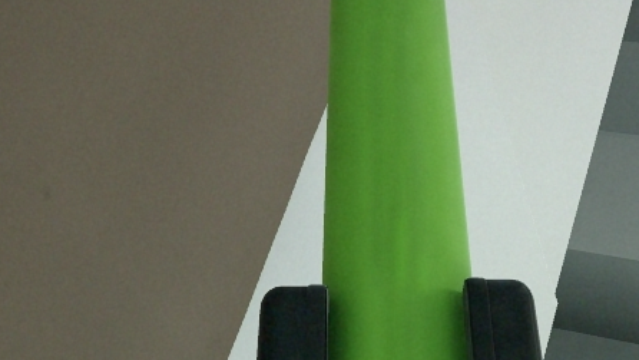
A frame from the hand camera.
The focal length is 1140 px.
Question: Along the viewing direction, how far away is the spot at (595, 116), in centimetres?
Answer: 150 centimetres

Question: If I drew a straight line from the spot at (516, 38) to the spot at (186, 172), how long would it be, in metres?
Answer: 0.61 metres

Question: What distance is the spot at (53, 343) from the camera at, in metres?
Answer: 0.47 metres

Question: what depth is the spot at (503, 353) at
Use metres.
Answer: 0.10 metres

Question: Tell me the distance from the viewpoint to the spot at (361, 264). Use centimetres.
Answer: 11 centimetres

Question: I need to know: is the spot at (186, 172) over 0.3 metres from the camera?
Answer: yes

